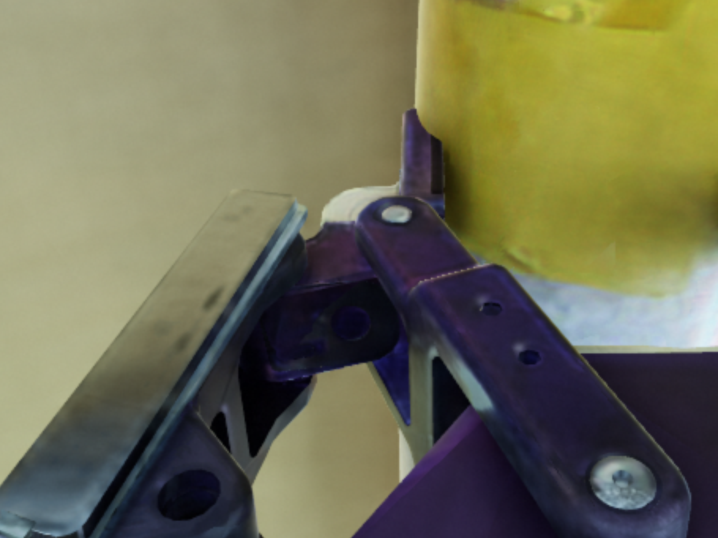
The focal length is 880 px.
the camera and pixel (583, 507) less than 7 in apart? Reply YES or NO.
YES.

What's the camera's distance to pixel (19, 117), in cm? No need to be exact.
It's 19 cm away.

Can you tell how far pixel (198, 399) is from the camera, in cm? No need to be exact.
10 cm or so.

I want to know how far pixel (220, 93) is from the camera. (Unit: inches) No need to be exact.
About 8 in.

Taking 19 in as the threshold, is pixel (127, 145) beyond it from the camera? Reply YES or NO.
NO.

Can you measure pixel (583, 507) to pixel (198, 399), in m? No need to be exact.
Approximately 0.04 m.

